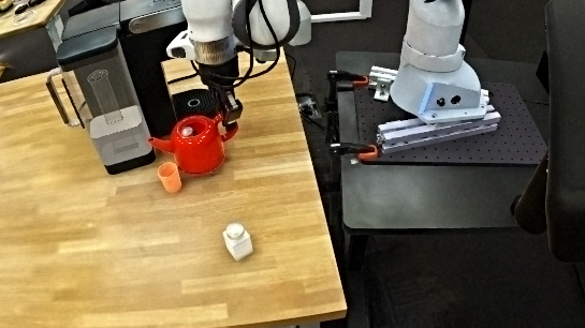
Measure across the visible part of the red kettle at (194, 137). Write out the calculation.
True span ~ 12.2 cm
Endpoints: (184, 119), (213, 170)
Apparent span = sqrt((213 - 184)**2 + (170 - 119)**2) = 59 px
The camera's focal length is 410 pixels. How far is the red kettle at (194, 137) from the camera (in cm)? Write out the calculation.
Depth = focal length * true span / apparent span = 410 * 12.2 / 59 = 84.8 cm
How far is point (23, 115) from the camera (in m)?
1.025
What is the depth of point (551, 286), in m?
1.355
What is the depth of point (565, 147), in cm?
10.5
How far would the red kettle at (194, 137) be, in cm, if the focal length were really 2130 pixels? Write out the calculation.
Depth = focal length * true span / apparent span = 2130 * 12.2 / 59 = 440.4 cm
